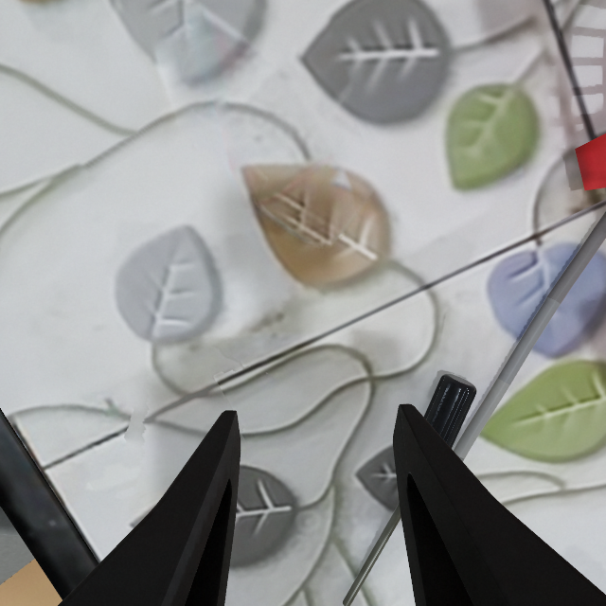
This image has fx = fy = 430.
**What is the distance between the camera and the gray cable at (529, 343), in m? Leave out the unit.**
0.166

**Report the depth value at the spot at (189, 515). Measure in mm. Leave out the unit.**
68

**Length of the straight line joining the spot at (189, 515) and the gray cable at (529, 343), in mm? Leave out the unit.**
144

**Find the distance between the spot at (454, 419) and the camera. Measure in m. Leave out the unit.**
0.162

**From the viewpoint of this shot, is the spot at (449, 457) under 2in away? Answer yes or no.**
no

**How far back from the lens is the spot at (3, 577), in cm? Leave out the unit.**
57.7

